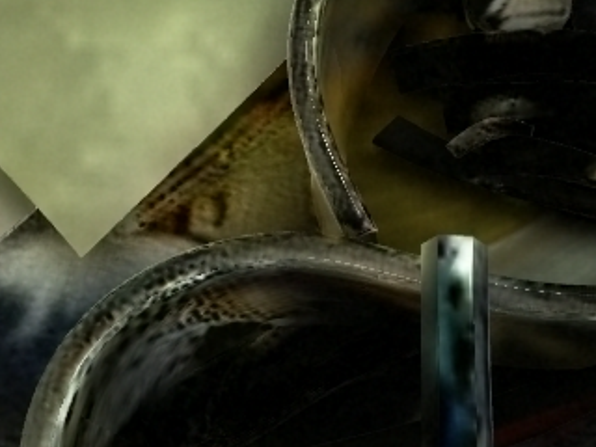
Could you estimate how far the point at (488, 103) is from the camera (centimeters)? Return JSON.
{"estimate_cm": 20.0}
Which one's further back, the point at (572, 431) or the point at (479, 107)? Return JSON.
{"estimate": "point at (479, 107)"}
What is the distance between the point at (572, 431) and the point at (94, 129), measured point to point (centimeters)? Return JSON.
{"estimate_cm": 10.6}
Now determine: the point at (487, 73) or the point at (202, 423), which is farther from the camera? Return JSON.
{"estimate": "point at (487, 73)"}
